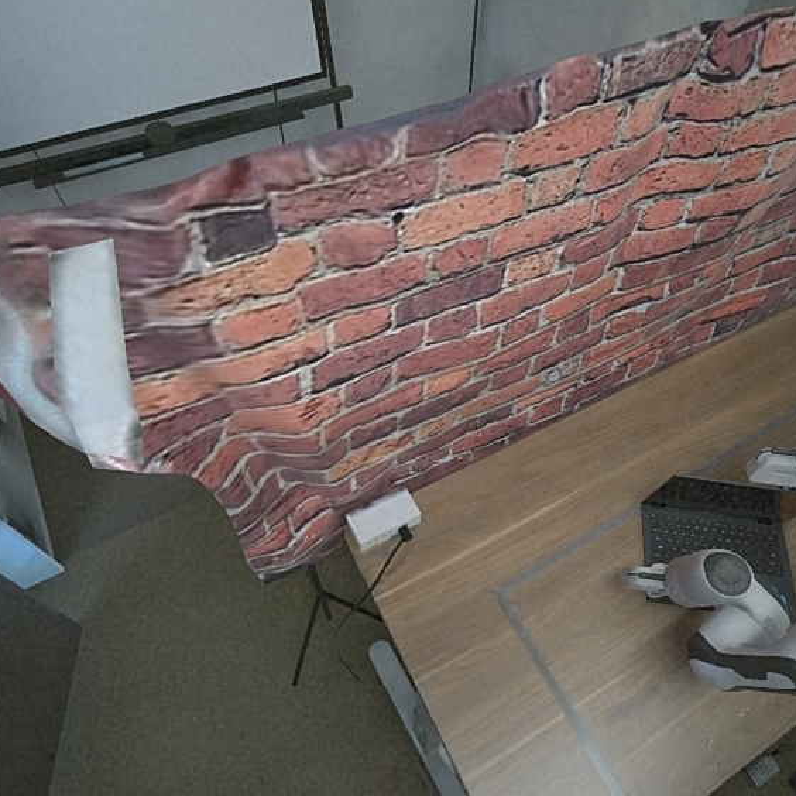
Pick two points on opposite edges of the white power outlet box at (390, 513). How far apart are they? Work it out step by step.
Real size ~ 14.1 cm
Edge pixels: (352, 533), (414, 502)
Size in the image = sqrt((414 - 352)**2 + (533 - 502)**2) = 69 px
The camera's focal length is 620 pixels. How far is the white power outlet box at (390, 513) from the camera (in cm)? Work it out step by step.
Distance = focal length * real size / size in the image = 620 * 14.1 / 69 = 126.7 cm
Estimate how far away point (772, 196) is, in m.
1.222
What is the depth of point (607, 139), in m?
0.882
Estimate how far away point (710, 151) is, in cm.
102.4
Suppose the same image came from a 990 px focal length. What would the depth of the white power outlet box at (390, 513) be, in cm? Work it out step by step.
Distance = focal length * real size / size in the image = 990 * 14.1 / 69 = 202.3 cm
